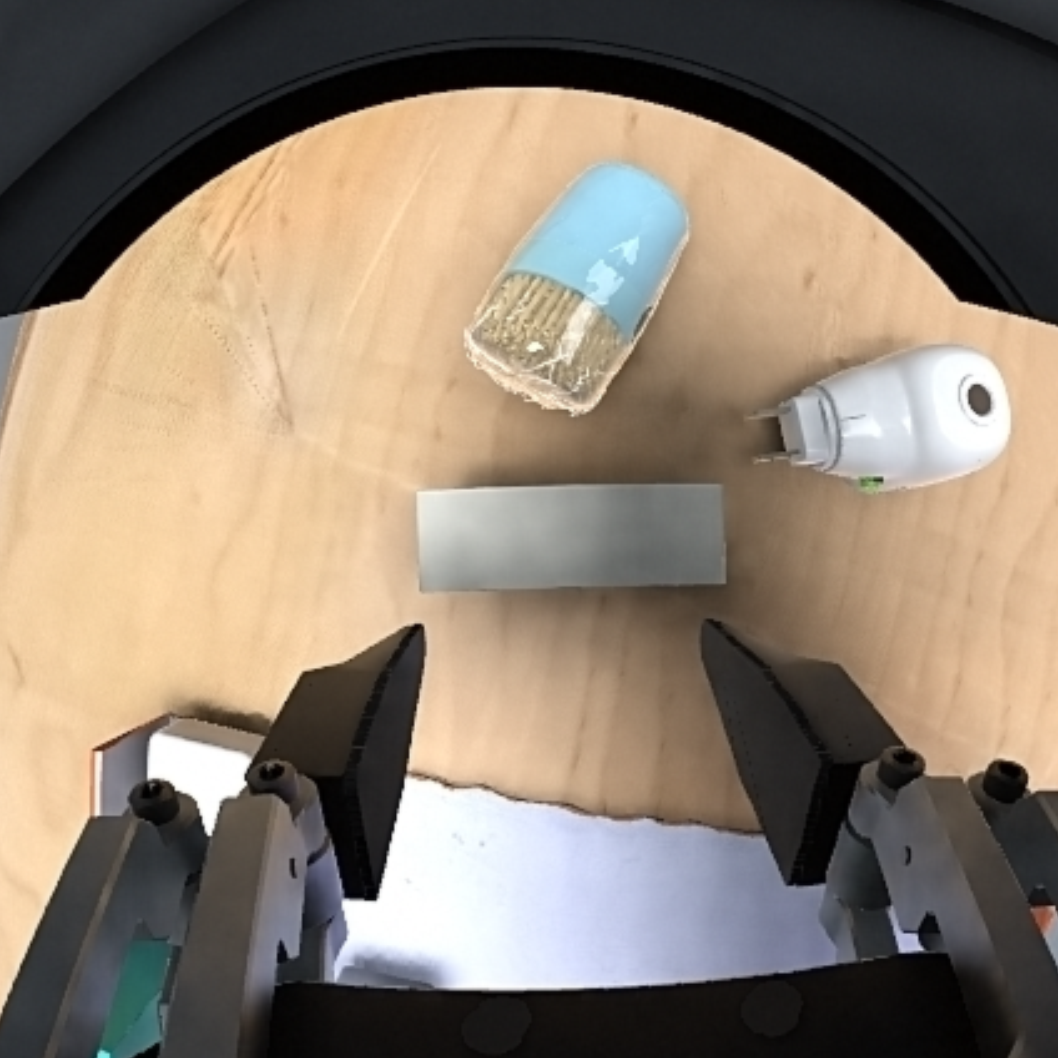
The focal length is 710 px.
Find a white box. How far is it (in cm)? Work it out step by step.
Pixel: (540, 522)
Endpoints: (416, 541), (723, 532)
Apparent size = √((723 − 416)² + (541 − 532)²) = 307 px
True size ≈ 7.0 cm
Distance = focal length × true size / apparent size = 710 × 7.0 / 307 = 16.2 cm
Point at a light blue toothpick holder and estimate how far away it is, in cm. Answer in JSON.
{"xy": [652, 245], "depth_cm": 16.6}
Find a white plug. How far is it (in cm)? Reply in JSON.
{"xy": [907, 400], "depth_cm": 15.8}
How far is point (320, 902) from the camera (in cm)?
7.2
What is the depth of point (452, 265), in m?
0.203
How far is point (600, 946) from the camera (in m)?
0.224
